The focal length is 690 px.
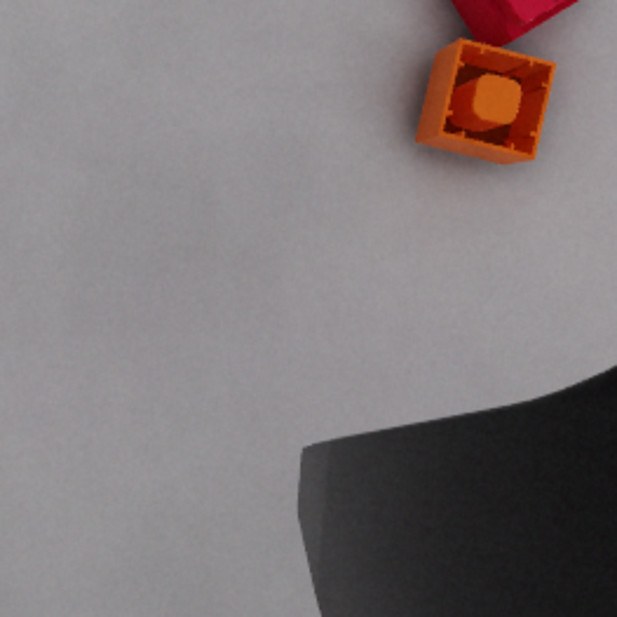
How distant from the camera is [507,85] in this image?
0.226 m

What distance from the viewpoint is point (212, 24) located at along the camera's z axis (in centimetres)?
22.6

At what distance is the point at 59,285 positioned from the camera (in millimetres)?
225

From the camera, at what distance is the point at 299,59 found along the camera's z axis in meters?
0.234

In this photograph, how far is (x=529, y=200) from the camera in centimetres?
25.8

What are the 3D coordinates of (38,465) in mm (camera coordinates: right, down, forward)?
(-92, 51, 232)

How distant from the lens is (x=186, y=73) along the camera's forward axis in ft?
0.741

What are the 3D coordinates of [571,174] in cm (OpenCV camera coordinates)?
(8.8, -5.0, 26.1)

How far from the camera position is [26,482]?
0.759ft

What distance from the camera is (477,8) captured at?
233 mm

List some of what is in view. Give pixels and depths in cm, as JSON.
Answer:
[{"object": "orange toy brick", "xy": [500, 97], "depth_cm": 22.6}]
